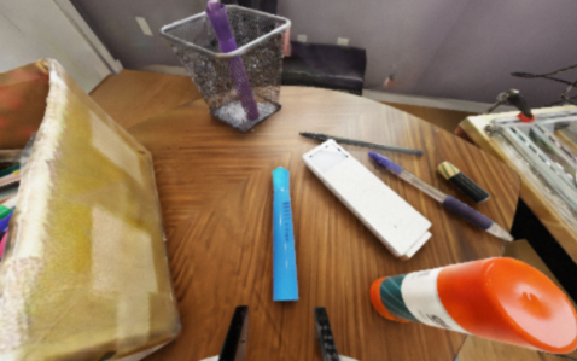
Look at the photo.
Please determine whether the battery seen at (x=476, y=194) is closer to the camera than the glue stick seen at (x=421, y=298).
No.
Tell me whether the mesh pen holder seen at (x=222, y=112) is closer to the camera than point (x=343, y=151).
No.
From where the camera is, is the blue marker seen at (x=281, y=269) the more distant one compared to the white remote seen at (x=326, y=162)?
No.
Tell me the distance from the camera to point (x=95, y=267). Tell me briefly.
Approximately 9.1cm.
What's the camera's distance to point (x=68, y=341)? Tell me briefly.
6.9cm.
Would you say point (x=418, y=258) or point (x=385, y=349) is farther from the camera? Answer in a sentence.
I think point (x=418, y=258).
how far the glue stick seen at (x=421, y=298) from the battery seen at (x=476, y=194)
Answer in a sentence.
That's roughly 15.6cm.
